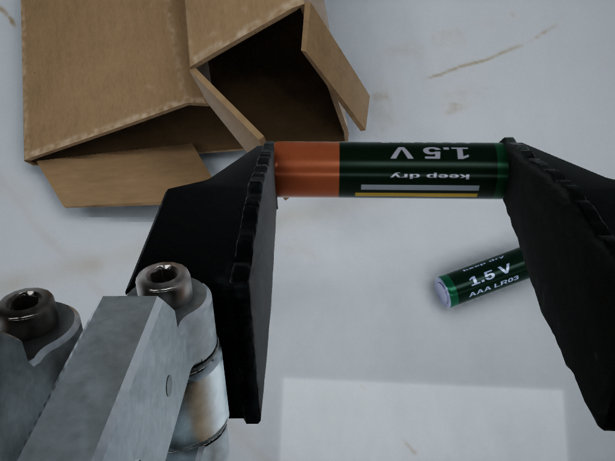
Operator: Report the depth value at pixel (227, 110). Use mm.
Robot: ~164 mm
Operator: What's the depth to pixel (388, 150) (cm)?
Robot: ~12.3 cm
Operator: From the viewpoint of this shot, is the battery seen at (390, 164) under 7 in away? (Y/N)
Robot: Y
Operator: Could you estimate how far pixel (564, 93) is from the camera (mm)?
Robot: ~243 mm
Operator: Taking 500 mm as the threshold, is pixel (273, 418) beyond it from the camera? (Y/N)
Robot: N
